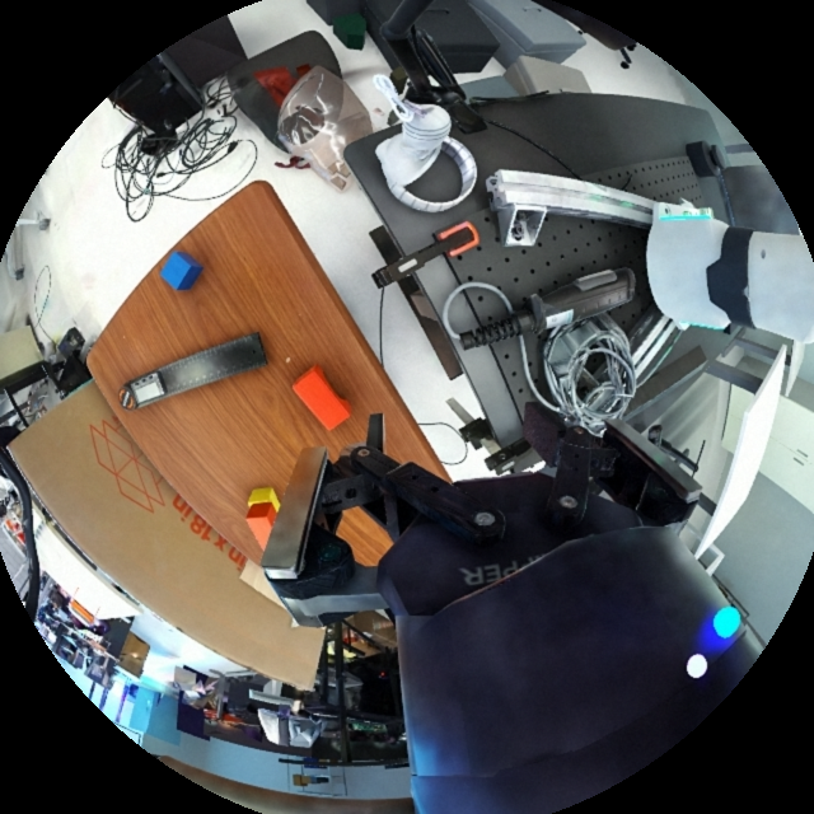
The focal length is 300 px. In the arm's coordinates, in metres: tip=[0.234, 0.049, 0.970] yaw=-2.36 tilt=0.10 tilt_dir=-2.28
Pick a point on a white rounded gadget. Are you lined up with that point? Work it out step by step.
White rounded gadget: pixel (419, 157)
Spot straight below the gripper: (371, 311)
Error right in the picture: about 0.012 m
Error up in the picture: about 0.198 m
Picture right, in the arm's axes = (cos(yaw), sin(yaw)) = (cos(-2.36), sin(-2.36)) = (-0.710, -0.704)
Picture up, in the arm's axes = (-sin(yaw), cos(yaw)) = (0.704, -0.710)
Move = error right * picture right + error up * picture up = 0.012 * (-0.710, -0.704) + 0.198 * (0.704, -0.710) = (0.131, -0.149) m
New position = tip + move = (0.234, 0.049) + (0.131, -0.149) = (0.365, -0.100) m
Distance to move = sqrt(0.131^2 + (-0.149)^2) = 0.198 m
Lined up (within 0.02 m)? 0.198 >= 0.02, so no
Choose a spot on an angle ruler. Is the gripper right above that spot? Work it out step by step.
Angle ruler: pixel (228, 360)
Spot straight below the gripper: (371, 311)
Error right in the picture: about -0.192 m
Error up in the picture: about 0.022 m, ignoring height (the point only appears below the landing spot because of the viewpoint)
Picture right, in the arm's axes = (cos(yaw), sin(yaw)) = (cos(-2.36), sin(-2.36)) = (-0.710, -0.704)
Picture up, in the arm's axes = (-sin(yaw), cos(yaw)) = (0.704, -0.710)
Move = error right * picture right + error up * picture up = -0.192 * (-0.710, -0.704) + 0.022 * (0.704, -0.710) = (0.152, 0.120) m
New position = tip + move = (0.234, 0.049) + (0.152, 0.120) = (0.386, 0.169) m
Distance to move = sqrt(0.152^2 + 0.120^2) = 0.194 m
Lined up (within 0.02 m)? 0.194 >= 0.02, so no
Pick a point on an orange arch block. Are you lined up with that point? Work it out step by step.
Orange arch block: pixel (309, 387)
Spot straight below the gripper: (371, 311)
Error right in the picture: about -0.103 m
Error up in the picture: about -0.013 m
Picture right, in the arm's axes = (cos(yaw), sin(yaw)) = (cos(-2.36), sin(-2.36)) = (-0.710, -0.704)
Picture up, in the arm's axes = (-sin(yaw), cos(yaw)) = (0.704, -0.710)
Move = error right * picture right + error up * picture up = -0.103 * (-0.710, -0.704) + (-0.013) * (0.704, -0.710) = (0.064, 0.082) m
New position = tip + move = (0.234, 0.049) + (0.064, 0.082) = (0.298, 0.131) m
Distance to move = sqrt(0.064^2 + 0.082^2) = 0.104 m
Lined up (within 0.02 m)? 0.104 >= 0.02, so no
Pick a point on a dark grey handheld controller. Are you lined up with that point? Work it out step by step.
Dark grey handheld controller: pixel (566, 309)
Spot straight below the gripper: (371, 311)
Error right in the picture: about 0.176 m
Error up in the picture: about 0.052 m
Picture right, in the arm's axes = (cos(yaw), sin(yaw)) = (cos(-2.36), sin(-2.36)) = (-0.710, -0.704)
Picture up, in the arm's axes = (-sin(yaw), cos(yaw)) = (0.704, -0.710)
Move = error right * picture right + error up * picture up = 0.176 * (-0.710, -0.704) + 0.052 * (0.704, -0.710) = (-0.088, -0.161) m
New position = tip + move = (0.234, 0.049) + (-0.088, -0.161) = (0.146, -0.112) m
Distance to move = sqrt((-0.088)^2 + (-0.161)^2) = 0.183 m
Lined up (within 0.02 m)? 0.183 >= 0.02, so no
